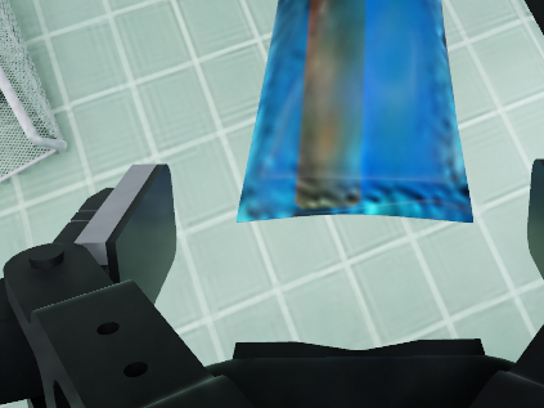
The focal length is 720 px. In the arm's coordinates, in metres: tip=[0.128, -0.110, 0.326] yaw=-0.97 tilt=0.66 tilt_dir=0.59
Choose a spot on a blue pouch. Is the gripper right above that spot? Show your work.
Blue pouch: at (372, 68)
Where the gripper would land: (343, 302)
Error right in the image ≈ 0.007 m
Error up in the image ≈ 0.042 m
Image right, in the arm's axes = (cos(yaw), sin(yaw)) = (cos(-0.97), sin(-0.97)) = (0.565, -0.825)
Image up, in the arm's axes = (-sin(yaw), cos(yaw)) = (0.825, 0.565)
Move = error right × image right + error up × image up = 0.007 × (0.565, -0.825) + 0.042 × (0.825, 0.565) = (0.039, 0.018) m
Target = tip + move = (0.128, -0.110) + (0.039, 0.018) = (0.167, -0.092) m
Length of the move = √(0.039² + 0.018²) = 0.043 m
Lined up (within 0.02 m)? 0.043 ≥ 0.02, so no
